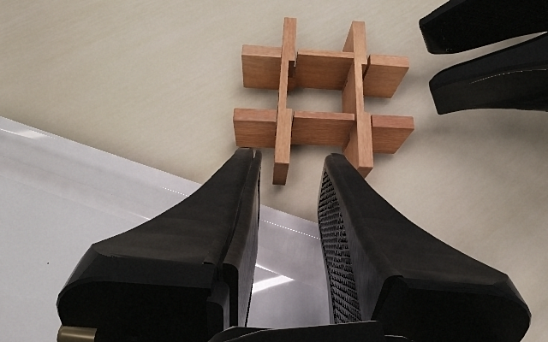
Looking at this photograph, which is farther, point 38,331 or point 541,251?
point 541,251

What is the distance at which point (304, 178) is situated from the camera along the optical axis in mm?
166

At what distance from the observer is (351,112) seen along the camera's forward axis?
6.28 inches

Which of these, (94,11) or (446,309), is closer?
(446,309)

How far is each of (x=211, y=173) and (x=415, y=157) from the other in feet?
0.314

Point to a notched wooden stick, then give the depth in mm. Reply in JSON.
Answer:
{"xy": [280, 142], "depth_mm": 144}

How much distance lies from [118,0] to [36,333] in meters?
0.169

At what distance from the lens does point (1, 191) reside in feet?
0.508

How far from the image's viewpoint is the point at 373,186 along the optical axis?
166 mm

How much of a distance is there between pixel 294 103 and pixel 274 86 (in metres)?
0.013

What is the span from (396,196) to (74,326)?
0.453 ft

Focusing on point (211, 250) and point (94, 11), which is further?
point (94, 11)

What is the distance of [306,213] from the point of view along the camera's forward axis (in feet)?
0.524

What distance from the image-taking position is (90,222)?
0.496ft

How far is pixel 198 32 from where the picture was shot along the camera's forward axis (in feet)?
0.641

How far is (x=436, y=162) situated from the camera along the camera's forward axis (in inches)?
6.74

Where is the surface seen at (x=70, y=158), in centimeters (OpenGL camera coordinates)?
(-8.5, 0.5, -15.2)

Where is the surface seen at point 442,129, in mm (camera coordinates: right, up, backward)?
(82, 20, -178)
